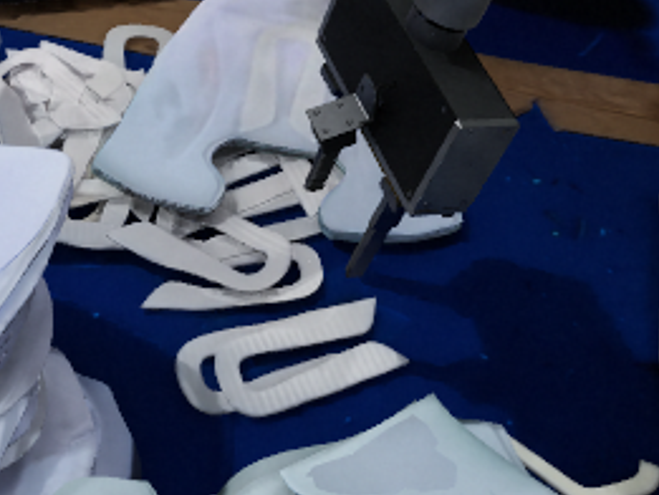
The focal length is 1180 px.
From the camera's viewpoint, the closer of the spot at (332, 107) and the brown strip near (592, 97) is the spot at (332, 107).
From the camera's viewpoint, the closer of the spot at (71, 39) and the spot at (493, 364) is the spot at (493, 364).
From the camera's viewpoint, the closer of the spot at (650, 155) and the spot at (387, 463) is the spot at (387, 463).
